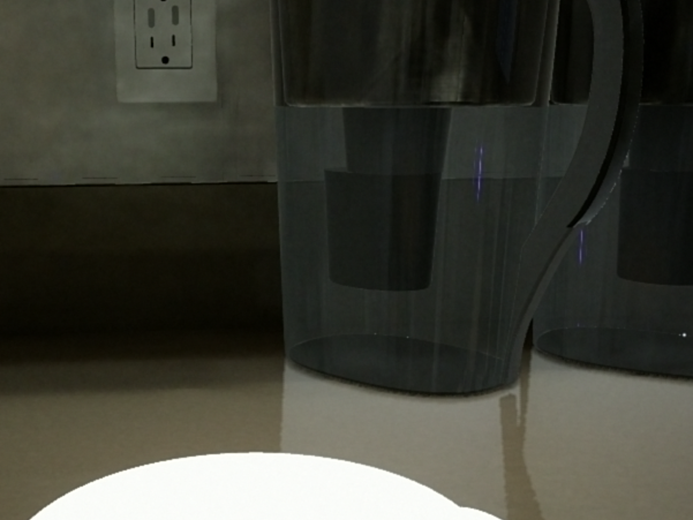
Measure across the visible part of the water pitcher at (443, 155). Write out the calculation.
Real size ~ 19.9 cm
Edge pixels: (276, 163), (629, 147)
Size in pixels = sqrt((629 - 276)**2 + (163 - 147)**2) = 353 px
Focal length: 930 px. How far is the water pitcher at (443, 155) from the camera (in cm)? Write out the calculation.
Distance = focal length * real size / size in pixels = 930 * 19.9 / 353 = 52.4 cm
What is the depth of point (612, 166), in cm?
47.5
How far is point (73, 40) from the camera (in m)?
0.639
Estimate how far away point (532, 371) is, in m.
0.576
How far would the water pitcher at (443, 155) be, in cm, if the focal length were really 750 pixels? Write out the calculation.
Distance = focal length * real size / size in pixels = 750 * 19.9 / 353 = 42.3 cm
